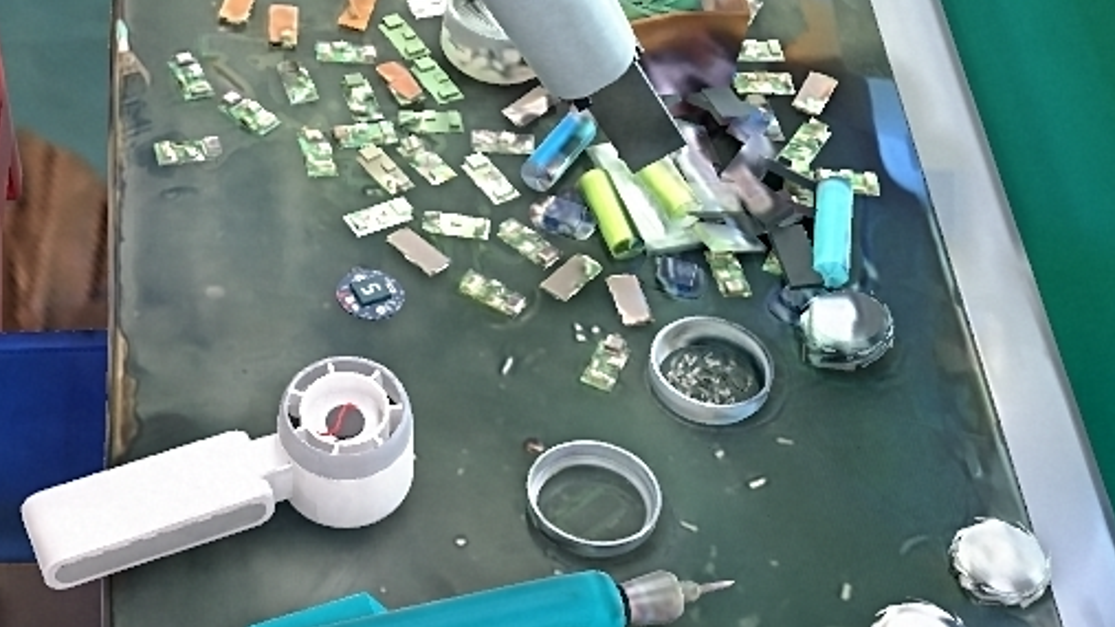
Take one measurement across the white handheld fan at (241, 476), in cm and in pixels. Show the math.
Physical size ≈ 16.7 cm
Edge pixels: (33, 546), (413, 419)
Size in pixels = √((413 - 33)² + (546 - 419)²) = 401 px
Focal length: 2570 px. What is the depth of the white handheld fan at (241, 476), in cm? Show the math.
Depth = focal length × physical size / size in pixels = 2570 × 16.7 / 401 = 107.0 cm
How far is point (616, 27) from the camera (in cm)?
109.0
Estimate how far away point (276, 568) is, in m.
1.096
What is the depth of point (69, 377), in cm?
187.9
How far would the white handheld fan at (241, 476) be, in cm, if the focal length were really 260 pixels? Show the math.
Depth = focal length × physical size / size in pixels = 260 × 16.7 / 401 = 10.8 cm
